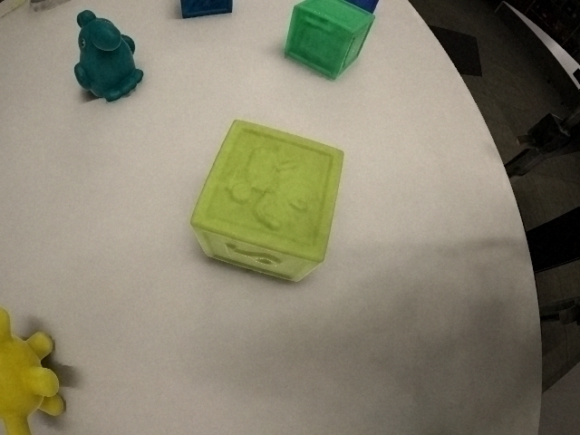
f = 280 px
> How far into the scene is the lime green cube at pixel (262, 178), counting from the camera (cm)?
Looks like 11 centimetres.
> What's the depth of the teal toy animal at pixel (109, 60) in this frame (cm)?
It's roughly 15 centimetres from the lens.
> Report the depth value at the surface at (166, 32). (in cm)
Around 22 centimetres.
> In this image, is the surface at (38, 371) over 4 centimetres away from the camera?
yes
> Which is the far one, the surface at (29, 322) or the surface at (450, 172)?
The surface at (450, 172) is further.
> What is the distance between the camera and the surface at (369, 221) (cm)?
About 18 centimetres from the camera.
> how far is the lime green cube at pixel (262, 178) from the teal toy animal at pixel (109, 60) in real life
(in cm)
It's about 16 centimetres.
